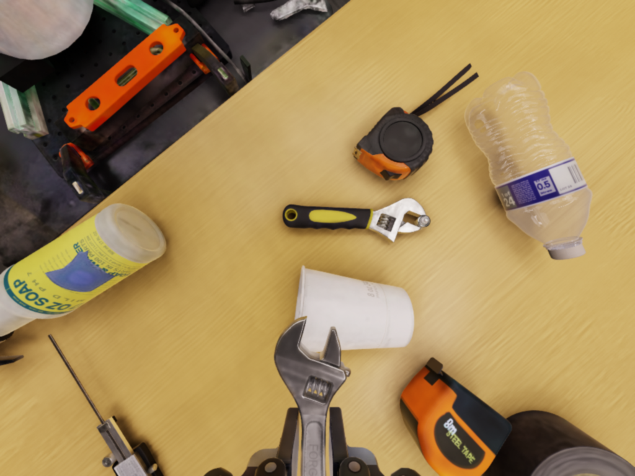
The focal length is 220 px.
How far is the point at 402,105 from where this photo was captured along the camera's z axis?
0.943 ft

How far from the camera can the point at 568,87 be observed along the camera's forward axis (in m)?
0.287

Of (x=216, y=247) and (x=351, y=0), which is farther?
(x=351, y=0)

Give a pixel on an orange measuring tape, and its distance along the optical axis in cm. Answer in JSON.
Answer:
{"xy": [435, 426], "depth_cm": 21.0}

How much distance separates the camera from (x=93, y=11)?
1.094 feet

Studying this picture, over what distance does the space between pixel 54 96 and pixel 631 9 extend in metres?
0.801

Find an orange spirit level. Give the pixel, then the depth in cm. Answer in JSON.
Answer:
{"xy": [171, 40], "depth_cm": 29.3}

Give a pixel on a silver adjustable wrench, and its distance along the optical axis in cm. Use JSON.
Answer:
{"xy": [296, 358], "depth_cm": 12.4}

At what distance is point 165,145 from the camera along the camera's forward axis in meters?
0.329

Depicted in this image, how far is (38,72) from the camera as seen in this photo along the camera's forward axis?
0.961 feet

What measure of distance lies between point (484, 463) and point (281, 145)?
1.283ft

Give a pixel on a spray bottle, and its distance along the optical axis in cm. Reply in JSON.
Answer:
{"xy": [53, 277], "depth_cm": 20.8}

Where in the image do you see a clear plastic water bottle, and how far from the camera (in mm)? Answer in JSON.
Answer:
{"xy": [500, 123], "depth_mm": 231}

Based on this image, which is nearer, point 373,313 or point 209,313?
point 373,313

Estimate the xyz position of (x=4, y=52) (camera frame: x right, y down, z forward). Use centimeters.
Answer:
(-38.6, -22.8, 27.6)

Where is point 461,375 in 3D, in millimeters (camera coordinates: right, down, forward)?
(167, 161, 261)

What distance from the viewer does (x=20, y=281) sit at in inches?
8.13

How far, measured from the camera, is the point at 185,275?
0.274m

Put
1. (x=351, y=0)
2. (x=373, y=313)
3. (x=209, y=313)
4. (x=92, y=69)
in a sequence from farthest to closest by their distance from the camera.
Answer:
(x=92, y=69) > (x=351, y=0) > (x=209, y=313) > (x=373, y=313)

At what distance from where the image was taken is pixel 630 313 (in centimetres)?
26.5

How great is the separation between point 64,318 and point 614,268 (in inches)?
26.15

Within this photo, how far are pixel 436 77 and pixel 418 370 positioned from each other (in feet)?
1.197
